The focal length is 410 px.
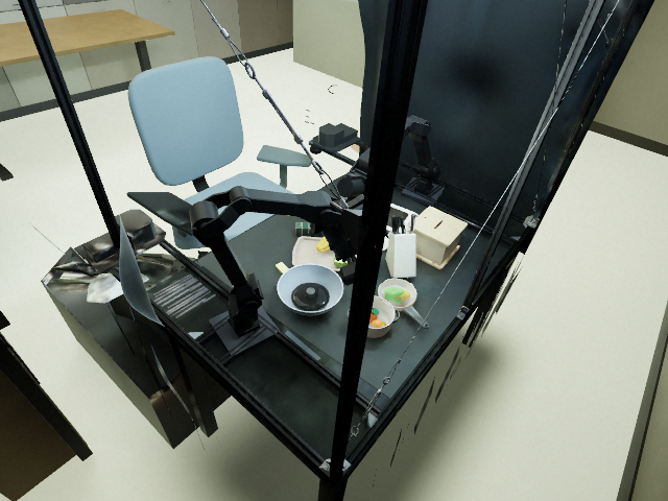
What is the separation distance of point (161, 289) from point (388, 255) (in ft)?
2.29

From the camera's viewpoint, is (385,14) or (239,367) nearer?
(239,367)

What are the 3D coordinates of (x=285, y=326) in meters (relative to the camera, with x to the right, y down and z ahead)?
(-0.135, 0.212, 1.144)

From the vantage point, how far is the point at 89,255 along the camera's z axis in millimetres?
1253

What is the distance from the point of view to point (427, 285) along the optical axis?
1291 mm

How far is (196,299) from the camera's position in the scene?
1.20 meters

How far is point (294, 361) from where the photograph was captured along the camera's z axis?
3.486 feet

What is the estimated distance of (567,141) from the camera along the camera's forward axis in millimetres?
1312

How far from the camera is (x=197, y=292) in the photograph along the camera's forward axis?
121.4cm

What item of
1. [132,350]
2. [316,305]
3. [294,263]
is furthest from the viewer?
[132,350]

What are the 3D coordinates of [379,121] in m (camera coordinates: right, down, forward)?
(0.037, -0.104, 0.331)

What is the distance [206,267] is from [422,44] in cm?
112.1

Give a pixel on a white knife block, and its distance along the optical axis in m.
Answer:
(399, 266), 1.271 m

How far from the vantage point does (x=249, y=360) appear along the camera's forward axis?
3.470 feet

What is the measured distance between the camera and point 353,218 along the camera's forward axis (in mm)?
403

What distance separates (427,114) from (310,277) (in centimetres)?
88.3

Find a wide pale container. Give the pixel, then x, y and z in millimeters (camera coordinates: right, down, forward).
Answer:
(311, 273), at (-69, 74, 1265)

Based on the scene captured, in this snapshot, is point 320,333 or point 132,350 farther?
point 132,350

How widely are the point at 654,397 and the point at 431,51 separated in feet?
5.85
